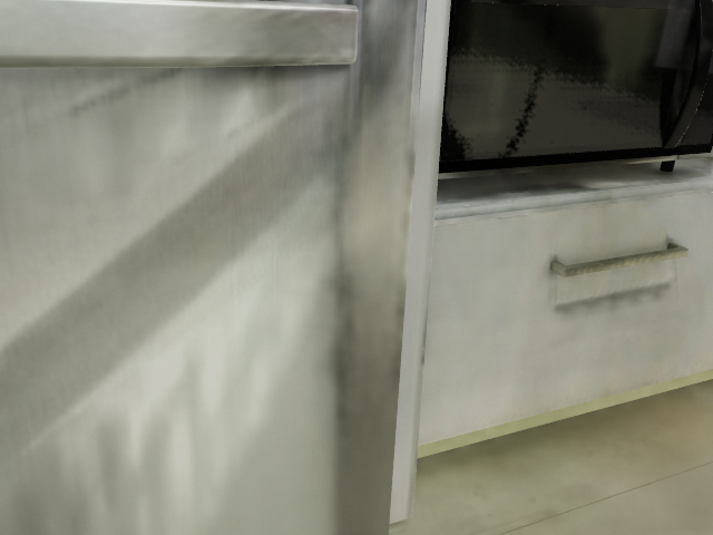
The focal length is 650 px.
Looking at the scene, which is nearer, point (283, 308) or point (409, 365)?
point (283, 308)

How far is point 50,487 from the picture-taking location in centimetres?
45.4

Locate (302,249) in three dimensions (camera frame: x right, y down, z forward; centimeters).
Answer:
(-3.9, -1.3, 47.0)

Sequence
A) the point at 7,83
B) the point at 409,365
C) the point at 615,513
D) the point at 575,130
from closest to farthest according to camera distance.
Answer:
1. the point at 7,83
2. the point at 409,365
3. the point at 575,130
4. the point at 615,513

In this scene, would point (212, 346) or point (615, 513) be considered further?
point (615, 513)

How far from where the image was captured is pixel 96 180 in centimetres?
39.5

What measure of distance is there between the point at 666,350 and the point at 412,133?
811mm

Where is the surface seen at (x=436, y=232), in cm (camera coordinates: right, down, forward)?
(10.0, -4.4, 81.8)

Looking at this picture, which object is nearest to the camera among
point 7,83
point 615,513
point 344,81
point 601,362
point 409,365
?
point 7,83

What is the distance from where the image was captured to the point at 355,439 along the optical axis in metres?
0.56

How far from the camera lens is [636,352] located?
3.488ft

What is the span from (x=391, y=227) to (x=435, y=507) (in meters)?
0.62

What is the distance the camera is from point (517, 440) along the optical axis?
3.690 feet

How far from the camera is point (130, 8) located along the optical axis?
1.094ft

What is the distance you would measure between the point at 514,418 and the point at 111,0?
851 mm

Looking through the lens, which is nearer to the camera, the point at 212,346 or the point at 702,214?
the point at 212,346

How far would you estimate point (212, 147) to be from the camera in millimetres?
417

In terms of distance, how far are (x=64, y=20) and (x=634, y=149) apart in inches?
32.87

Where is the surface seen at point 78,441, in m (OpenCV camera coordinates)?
(-0.193, 0.121, 0.450)

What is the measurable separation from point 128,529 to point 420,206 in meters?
0.44

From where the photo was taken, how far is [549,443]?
44.15 inches

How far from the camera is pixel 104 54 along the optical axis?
1.095 ft

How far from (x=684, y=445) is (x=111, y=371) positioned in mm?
1031
